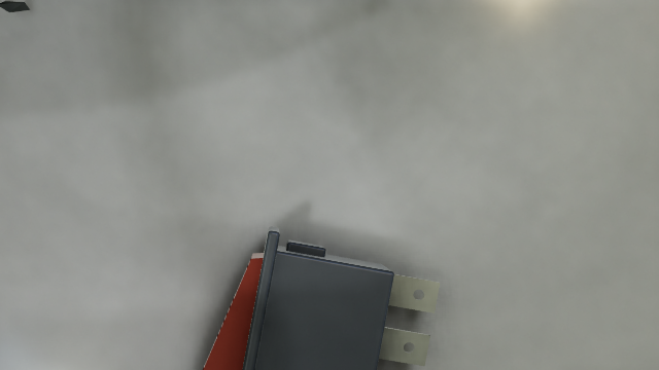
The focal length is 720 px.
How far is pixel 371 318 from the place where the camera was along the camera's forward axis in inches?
4.02

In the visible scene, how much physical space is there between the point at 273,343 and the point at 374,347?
0.014m

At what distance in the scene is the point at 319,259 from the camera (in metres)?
0.102

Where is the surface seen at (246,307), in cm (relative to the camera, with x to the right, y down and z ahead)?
(-1.2, 1.7, 10.2)

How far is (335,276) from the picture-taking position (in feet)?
0.334

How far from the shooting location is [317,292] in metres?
0.102

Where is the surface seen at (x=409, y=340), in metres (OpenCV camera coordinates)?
(0.012, 0.023, 0.108)

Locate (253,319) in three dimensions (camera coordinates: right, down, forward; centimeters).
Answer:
(-1.0, 1.9, 10.0)

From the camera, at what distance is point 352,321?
102 mm

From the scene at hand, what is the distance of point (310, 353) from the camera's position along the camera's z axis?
101mm

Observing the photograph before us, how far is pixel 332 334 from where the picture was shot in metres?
0.102

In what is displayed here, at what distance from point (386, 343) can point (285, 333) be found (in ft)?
0.054

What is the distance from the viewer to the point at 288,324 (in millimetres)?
101

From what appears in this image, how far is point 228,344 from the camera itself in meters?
0.102
